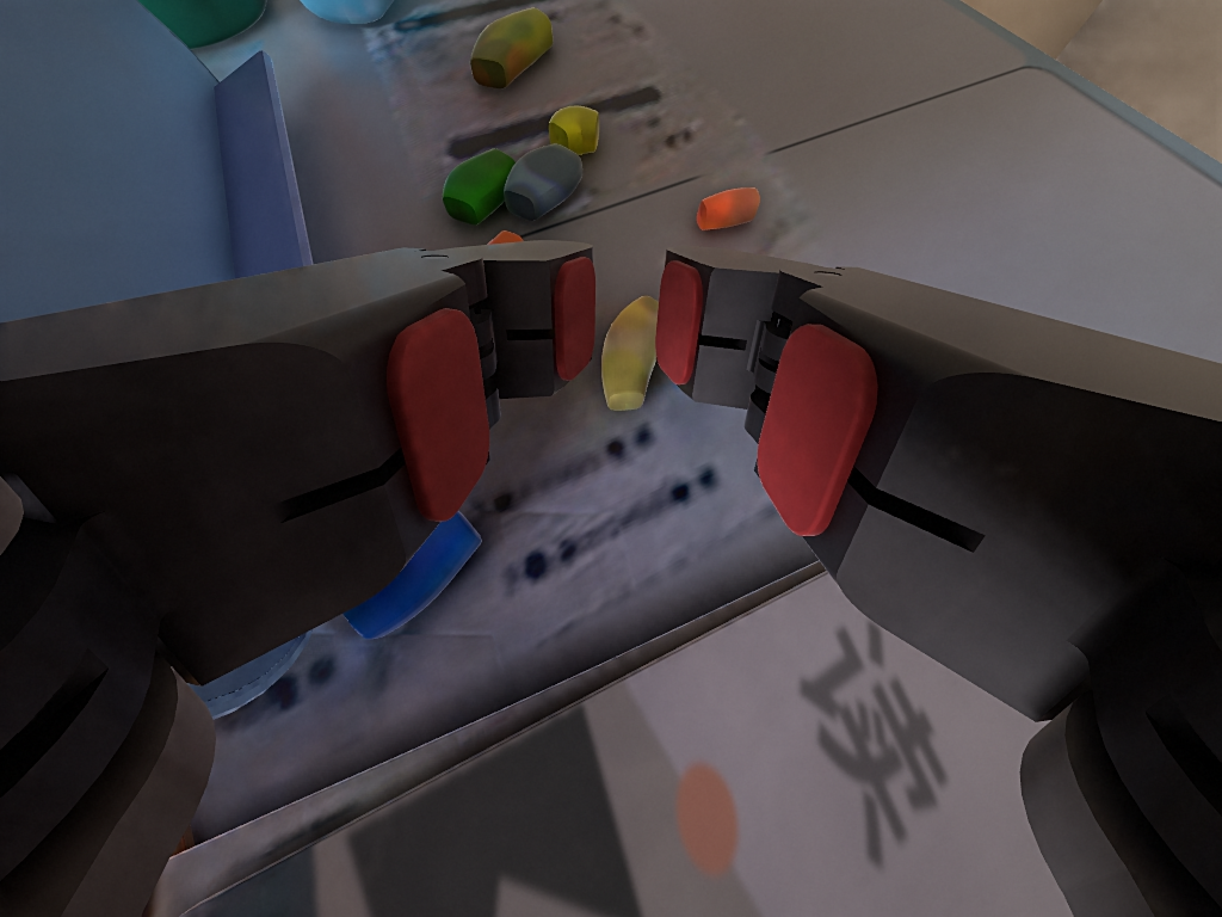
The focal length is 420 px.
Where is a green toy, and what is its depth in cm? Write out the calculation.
Position in the image: (473, 190)
Opposite edges: (449, 214), (508, 155)
Size in pixels = √((508 − 449)² + (214 − 155)²) = 83 px
Actual size ≈ 4.3 cm
Depth = focal length × actual size ÷ size in pixels = 420 × 4.3 ÷ 83 = 21.8 cm
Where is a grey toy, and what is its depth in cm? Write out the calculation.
Position in the image: (563, 168)
Opposite edges: (506, 204), (577, 155)
Size in pixels = √((577 − 506)² + (204 − 155)²) = 86 px
Actual size ≈ 4.5 cm
Depth = focal length × actual size ÷ size in pixels = 420 × 4.5 ÷ 86 = 22.0 cm
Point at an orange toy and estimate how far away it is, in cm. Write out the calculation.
Position in the image: (745, 201)
Opposite edges: (697, 214), (760, 202)
Size in pixels = √((760 − 697)² + (214 − 202)²) = 64 px
Actual size ≈ 3.1 cm
Depth = focal length × actual size ÷ size in pixels = 420 × 3.1 ÷ 64 = 20.3 cm
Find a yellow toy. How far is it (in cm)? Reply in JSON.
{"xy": [621, 387], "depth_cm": 16.3}
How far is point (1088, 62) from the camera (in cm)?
82.7
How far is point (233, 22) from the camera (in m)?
0.262
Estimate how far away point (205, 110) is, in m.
0.199
